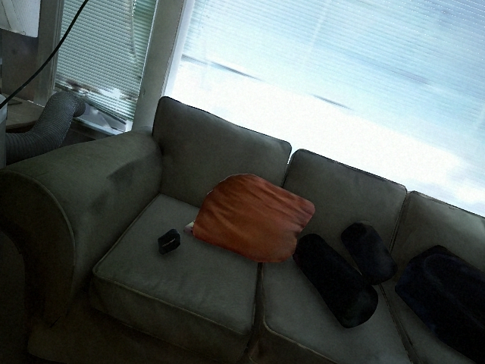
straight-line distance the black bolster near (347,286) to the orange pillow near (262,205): 44 cm
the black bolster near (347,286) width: 15 cm
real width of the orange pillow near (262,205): 41 cm
